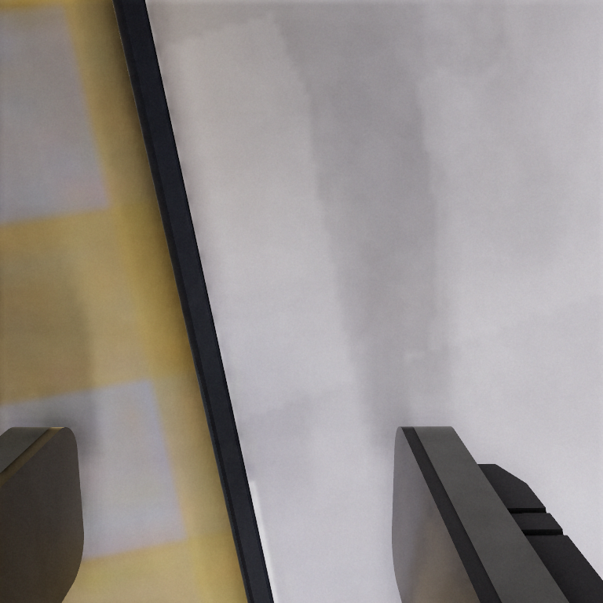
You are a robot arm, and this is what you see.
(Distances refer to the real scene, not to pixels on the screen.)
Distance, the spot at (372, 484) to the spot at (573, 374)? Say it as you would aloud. four centimetres
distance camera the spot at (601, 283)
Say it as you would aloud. nine centimetres
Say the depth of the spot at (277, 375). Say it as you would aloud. nine centimetres
